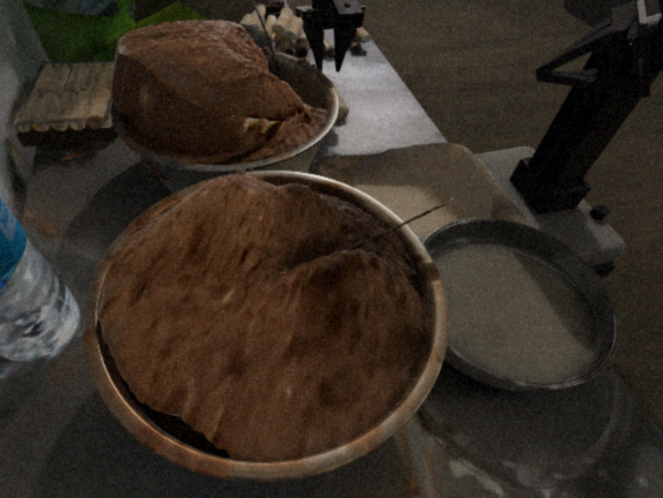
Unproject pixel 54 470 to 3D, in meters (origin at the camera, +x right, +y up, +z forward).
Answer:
(-0.250, -0.200, 0.354)

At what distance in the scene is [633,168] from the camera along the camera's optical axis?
1770mm

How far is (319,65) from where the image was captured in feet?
2.358

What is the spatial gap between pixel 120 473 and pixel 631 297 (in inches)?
58.10

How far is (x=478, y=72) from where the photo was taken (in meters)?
2.194

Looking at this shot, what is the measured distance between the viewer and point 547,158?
1182 millimetres

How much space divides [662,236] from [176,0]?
168.7 centimetres

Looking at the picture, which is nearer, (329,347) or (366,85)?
(329,347)

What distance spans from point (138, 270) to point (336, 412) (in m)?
0.198

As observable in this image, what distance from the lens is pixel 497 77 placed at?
2169 mm

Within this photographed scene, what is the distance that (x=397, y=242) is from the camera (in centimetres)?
41.7

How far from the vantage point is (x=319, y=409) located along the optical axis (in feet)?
0.977

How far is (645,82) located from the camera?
451mm

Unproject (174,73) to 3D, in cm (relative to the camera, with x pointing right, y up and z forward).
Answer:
(-18.1, 20.2, 46.4)

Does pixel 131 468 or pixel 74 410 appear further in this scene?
pixel 74 410

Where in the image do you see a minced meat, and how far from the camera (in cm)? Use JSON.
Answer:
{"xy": [191, 333], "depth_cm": 30.9}

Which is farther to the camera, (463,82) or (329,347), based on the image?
(463,82)

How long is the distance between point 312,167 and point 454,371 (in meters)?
0.348
